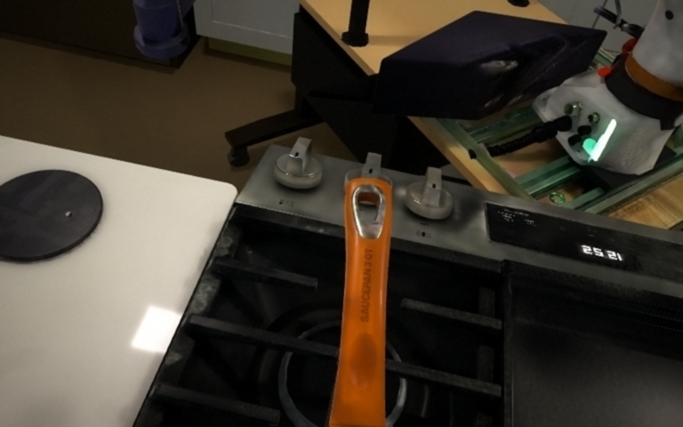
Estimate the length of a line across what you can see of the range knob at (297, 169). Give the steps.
Physical span ~ 5.7 cm
Edges: (295, 188), (302, 137)
Apparent span = sqrt((302 - 295)**2 + (188 - 137)**2) = 51 px
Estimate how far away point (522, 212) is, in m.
0.609
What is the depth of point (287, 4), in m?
1.938
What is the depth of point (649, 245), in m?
0.590
